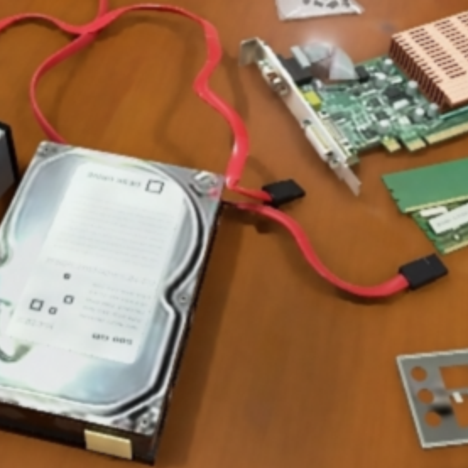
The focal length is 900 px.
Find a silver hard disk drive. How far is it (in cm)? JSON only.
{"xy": [100, 352], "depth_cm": 39.5}
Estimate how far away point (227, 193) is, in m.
0.50
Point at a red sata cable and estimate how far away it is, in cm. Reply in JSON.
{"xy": [413, 272], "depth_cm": 46.3}
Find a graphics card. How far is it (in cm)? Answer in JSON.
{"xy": [428, 85], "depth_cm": 53.9}
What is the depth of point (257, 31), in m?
0.60
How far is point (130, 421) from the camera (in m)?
0.38
